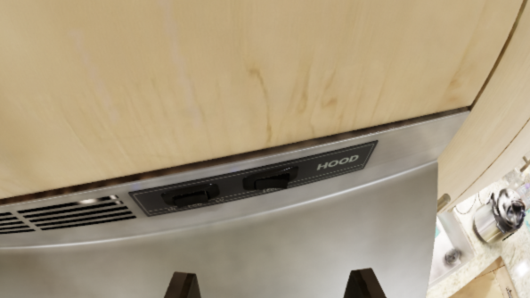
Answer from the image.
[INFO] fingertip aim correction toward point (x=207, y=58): left by 0.023 m, up by 0.078 m
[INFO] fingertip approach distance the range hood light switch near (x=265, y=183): 0.062 m
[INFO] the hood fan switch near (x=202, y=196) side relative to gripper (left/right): left
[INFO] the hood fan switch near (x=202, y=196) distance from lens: 0.133 m
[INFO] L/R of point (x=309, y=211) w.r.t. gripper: right
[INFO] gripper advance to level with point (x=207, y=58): 0.020 m
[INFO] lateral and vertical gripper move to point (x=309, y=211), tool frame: right by 0.030 m, down by 0.022 m
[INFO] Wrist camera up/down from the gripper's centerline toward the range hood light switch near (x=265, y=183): up
